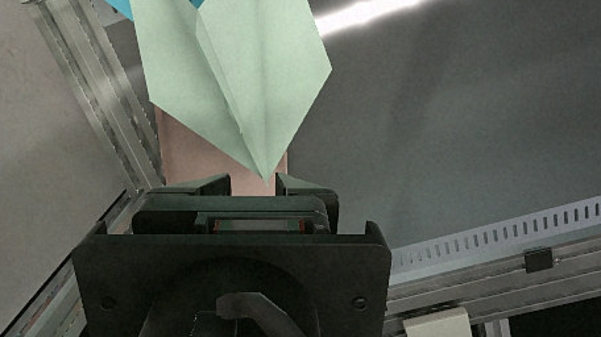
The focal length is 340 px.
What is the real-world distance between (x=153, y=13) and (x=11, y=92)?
154mm

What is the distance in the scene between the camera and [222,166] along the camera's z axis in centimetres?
36.2

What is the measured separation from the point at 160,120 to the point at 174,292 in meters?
0.26

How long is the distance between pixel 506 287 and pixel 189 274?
478 mm

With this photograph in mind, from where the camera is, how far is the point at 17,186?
25.0cm

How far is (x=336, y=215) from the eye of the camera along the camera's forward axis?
140 millimetres

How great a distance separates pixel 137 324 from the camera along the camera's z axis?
12.1 cm

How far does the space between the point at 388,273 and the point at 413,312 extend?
408mm

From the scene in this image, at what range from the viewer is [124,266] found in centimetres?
11.1

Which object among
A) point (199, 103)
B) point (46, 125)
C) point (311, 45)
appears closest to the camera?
point (311, 45)

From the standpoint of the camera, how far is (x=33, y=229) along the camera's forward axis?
0.26 m

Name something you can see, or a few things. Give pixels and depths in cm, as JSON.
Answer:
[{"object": "mint paper plane", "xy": [251, 42], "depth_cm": 21.8}]

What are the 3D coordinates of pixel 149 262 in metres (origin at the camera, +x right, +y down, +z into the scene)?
(-0.049, 0.029, 0.111)

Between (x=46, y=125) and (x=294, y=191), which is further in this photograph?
(x=46, y=125)

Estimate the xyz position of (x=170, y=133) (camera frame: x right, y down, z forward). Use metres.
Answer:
(-0.136, -0.038, 0.342)

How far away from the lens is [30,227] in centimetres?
25.6

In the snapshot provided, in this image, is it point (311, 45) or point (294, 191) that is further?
point (311, 45)

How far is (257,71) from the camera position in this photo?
0.24 metres
